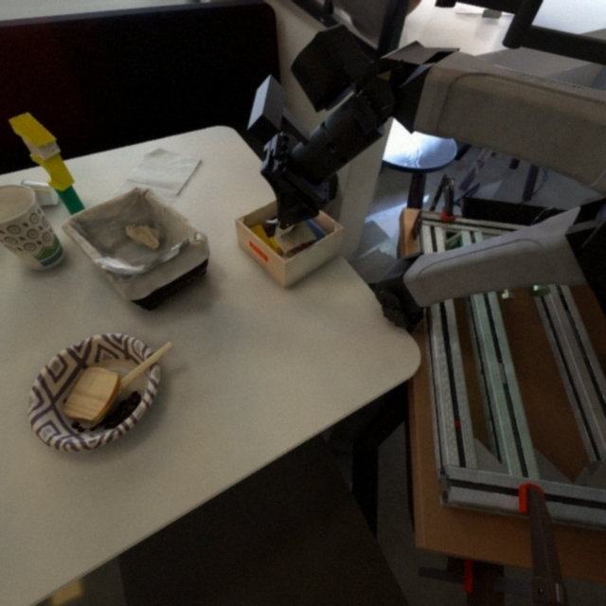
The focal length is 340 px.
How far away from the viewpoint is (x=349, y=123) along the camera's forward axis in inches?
14.90

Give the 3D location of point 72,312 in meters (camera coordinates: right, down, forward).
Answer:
(-0.356, 0.015, 0.523)

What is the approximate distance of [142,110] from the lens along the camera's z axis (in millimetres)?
1180

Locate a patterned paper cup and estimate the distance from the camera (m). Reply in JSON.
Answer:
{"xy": [28, 217], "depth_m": 0.491}

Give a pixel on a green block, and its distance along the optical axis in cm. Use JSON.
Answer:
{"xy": [65, 195], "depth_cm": 60.6}

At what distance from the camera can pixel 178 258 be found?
0.489 meters

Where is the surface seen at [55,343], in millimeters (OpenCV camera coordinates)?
(-360, 58, 492)

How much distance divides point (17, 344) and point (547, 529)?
698 millimetres

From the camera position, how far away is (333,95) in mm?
378

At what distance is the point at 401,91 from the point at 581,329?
0.472 metres

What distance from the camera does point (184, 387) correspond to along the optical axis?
0.465m

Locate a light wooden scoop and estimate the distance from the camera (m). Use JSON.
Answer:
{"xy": [95, 400], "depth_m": 0.422}

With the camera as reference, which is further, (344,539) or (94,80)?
(94,80)

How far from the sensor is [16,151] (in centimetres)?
109.2

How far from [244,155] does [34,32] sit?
2.468 feet

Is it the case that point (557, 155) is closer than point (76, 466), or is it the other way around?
point (557, 155)

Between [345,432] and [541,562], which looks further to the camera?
[345,432]

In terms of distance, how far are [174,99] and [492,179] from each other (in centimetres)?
177.8

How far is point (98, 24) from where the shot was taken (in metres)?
0.993

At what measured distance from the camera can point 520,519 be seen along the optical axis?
0.408 m
